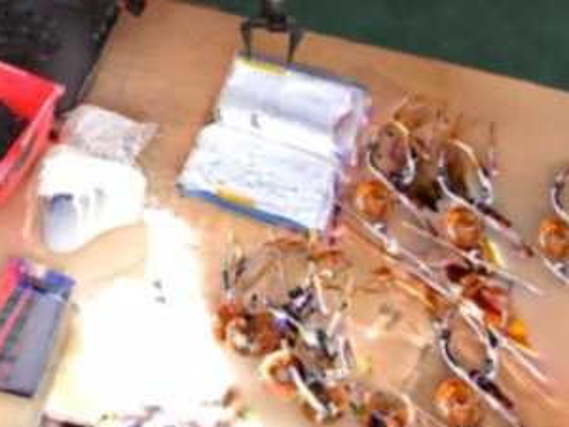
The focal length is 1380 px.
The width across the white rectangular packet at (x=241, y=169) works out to 32 cm.
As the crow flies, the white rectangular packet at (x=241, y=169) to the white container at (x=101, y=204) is 34 cm.
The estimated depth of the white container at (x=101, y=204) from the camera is 290 cm.
